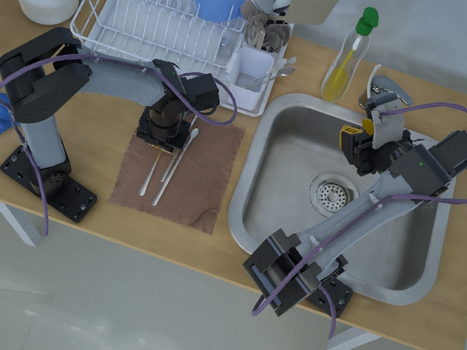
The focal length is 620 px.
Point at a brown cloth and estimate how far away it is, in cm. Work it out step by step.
Position in the image: (200, 180)
Opposite edges: (127, 149), (229, 182)
Apparent span = sqrt((229 - 127)**2 + (182 - 149)**2) = 107 px
Physical span ~ 22.5 cm
Depth = focal length * physical span / apparent span = 620 * 22.5 / 107 = 130.4 cm
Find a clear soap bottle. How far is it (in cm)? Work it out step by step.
Position in the image: (357, 45)
Opposite edges: (334, 60), (355, 71)
Apparent span = sqrt((355 - 334)**2 + (71 - 60)**2) = 24 px
Physical span ~ 4.9 cm
Depth = focal length * physical span / apparent span = 620 * 4.9 / 24 = 126.6 cm
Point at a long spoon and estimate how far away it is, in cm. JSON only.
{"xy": [288, 70], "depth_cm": 121.7}
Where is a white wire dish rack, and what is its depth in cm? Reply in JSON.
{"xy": [79, 7], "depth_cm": 128.6}
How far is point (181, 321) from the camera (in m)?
2.071
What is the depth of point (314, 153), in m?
1.517
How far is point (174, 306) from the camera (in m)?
2.086
